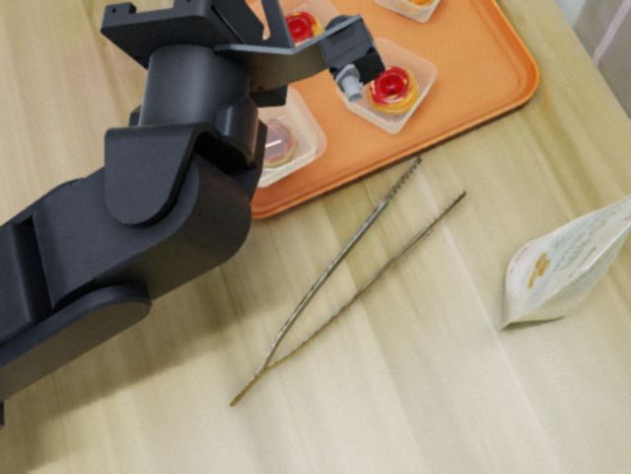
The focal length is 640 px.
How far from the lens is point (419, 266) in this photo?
0.519 meters

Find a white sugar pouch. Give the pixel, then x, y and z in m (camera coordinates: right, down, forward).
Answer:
[535,272], at (0.144, 0.023, 0.418)

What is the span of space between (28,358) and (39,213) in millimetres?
79

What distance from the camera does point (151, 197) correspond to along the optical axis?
1.008ft

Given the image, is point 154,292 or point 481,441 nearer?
point 154,292

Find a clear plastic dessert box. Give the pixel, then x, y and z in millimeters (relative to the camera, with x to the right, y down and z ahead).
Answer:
(413, 13), at (89, -202, 579)

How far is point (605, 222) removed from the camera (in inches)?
14.31

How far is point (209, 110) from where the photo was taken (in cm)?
33.1

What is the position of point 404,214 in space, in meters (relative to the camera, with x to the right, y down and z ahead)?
(0.075, -0.019, 0.535)

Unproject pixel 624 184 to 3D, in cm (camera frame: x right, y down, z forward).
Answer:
(25.2, -4.3, 52.2)

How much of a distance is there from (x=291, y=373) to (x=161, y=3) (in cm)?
38.7

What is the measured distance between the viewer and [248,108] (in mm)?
342

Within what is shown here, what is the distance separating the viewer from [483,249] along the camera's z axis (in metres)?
0.518

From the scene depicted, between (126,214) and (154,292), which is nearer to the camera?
(126,214)

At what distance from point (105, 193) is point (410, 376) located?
28.0 cm

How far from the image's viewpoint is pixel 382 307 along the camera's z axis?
51.2cm

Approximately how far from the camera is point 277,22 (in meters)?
0.403

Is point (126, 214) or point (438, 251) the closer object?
point (126, 214)

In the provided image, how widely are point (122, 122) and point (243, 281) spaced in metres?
0.196
